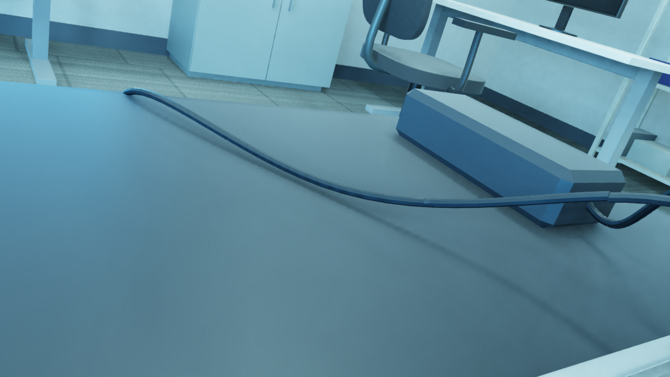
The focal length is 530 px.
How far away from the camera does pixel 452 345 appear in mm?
169

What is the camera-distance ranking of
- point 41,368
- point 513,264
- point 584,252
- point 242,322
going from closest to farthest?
point 41,368
point 242,322
point 513,264
point 584,252

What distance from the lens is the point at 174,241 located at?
0.597ft

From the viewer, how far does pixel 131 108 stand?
287 mm

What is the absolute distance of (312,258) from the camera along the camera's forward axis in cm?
19.5

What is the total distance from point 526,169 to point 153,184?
7.56 inches

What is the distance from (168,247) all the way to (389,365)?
82mm

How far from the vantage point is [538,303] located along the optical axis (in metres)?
0.209

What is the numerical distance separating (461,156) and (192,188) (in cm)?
17.3

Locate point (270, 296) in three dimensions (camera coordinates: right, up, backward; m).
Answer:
(-0.020, -0.034, -0.168)

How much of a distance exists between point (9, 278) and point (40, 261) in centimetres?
1.1

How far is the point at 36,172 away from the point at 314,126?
180 mm

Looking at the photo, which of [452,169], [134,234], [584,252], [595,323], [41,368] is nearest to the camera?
[41,368]

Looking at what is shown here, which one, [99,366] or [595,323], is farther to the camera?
[595,323]

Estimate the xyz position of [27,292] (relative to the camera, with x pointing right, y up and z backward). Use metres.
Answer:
(-0.082, -0.028, -0.142)

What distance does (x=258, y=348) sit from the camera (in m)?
0.145

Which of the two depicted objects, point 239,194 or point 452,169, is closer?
point 239,194

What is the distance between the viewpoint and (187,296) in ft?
0.515

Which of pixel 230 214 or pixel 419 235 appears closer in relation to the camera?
pixel 230 214

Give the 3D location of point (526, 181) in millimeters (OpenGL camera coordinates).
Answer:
(104, 4, -287)

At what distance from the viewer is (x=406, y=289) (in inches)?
7.58

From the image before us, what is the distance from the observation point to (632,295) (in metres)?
0.238

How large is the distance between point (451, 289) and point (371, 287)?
0.034 meters
